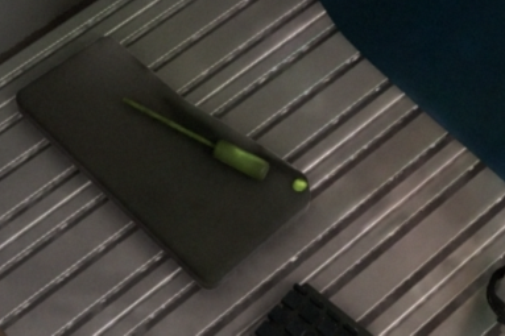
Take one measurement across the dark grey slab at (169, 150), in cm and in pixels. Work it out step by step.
Real span ~ 26.5 cm
Edges: (70, 56), (267, 245)
Span in pixels = sqrt((267 - 70)**2 + (245 - 56)**2) = 273 px
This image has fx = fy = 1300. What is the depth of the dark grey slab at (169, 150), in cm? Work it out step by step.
Depth = focal length * real span / span in pixels = 1300 * 26.5 / 273 = 126.2 cm
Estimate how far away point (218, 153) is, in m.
1.176
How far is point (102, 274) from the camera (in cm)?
115.0
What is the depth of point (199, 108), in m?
1.217
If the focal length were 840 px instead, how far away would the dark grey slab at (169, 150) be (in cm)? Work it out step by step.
Depth = focal length * real span / span in pixels = 840 * 26.5 / 273 = 81.5 cm
